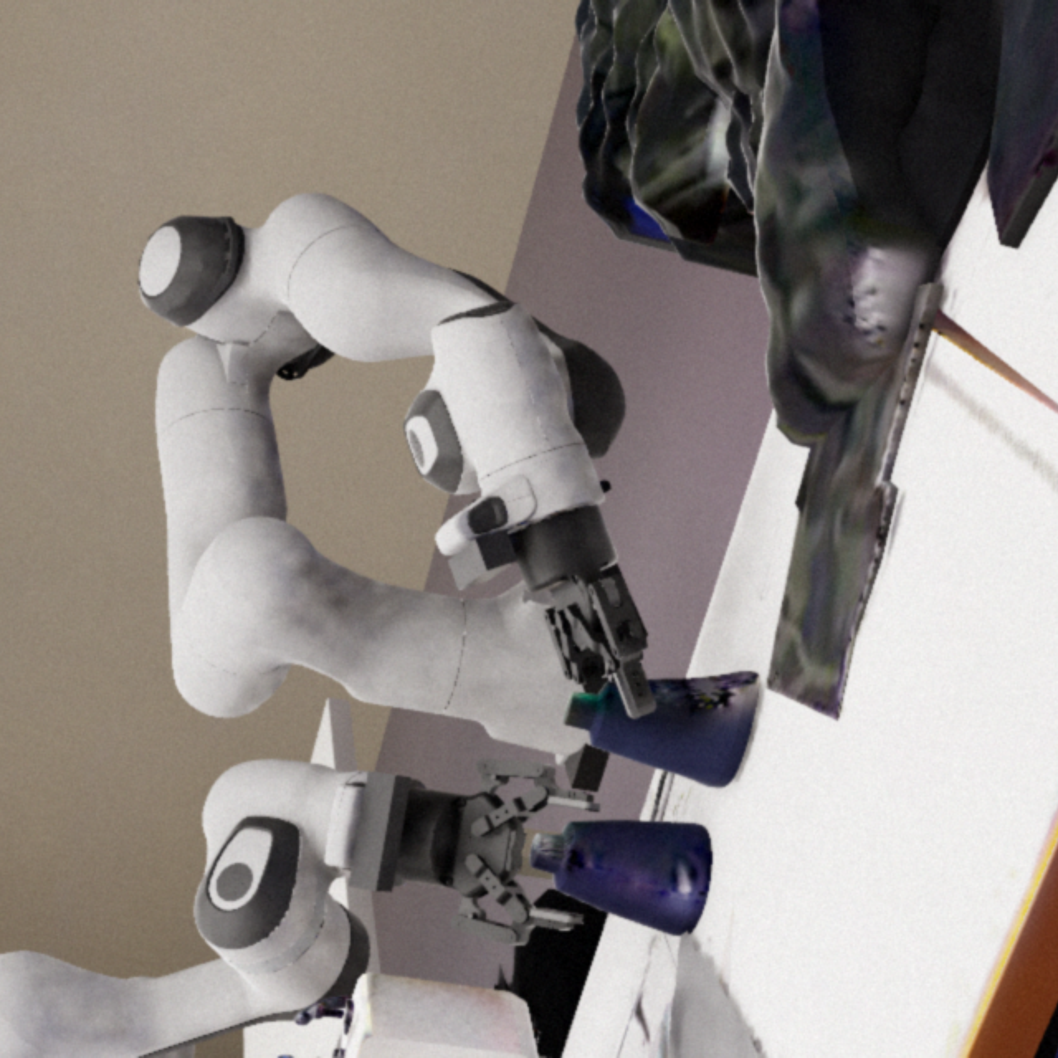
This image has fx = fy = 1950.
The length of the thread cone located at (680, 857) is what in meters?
0.12m

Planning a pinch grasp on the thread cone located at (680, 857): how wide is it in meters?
0.08m

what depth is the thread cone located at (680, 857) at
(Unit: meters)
1.51m

